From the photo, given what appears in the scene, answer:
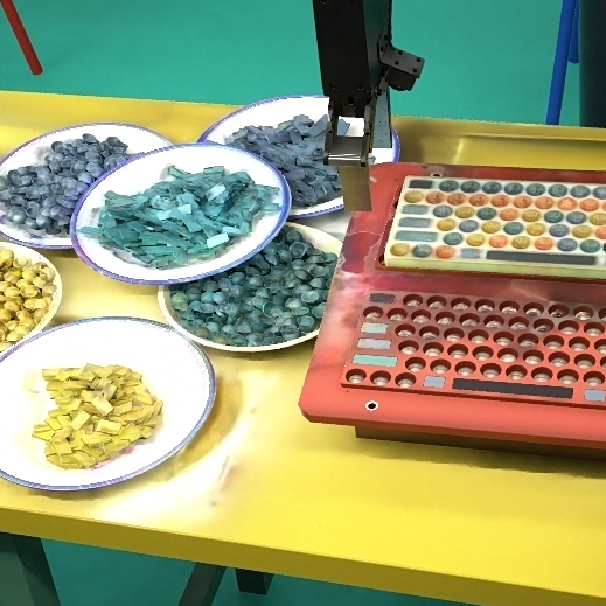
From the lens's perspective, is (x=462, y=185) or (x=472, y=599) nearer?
(x=472, y=599)

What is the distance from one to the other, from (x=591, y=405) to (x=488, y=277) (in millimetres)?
176

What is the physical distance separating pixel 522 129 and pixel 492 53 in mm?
1560

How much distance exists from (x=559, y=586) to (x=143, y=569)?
114.0 cm

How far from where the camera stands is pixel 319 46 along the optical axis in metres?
1.283

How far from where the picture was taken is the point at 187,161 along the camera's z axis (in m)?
1.636

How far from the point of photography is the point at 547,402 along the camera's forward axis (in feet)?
4.129

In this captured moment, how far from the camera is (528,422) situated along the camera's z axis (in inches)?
49.17

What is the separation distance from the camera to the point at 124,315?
5.017ft

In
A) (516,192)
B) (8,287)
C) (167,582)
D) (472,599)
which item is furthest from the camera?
(167,582)

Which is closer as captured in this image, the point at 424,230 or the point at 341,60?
the point at 341,60

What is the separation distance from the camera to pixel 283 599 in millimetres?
2211

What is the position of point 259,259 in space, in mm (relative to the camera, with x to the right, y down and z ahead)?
(-41, -41, 1534)

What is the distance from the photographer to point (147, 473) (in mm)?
1366

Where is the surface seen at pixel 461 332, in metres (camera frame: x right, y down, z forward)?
(0.129, 0.024, 1.330)

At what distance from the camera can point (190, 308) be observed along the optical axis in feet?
4.904

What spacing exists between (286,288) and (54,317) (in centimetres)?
22.3
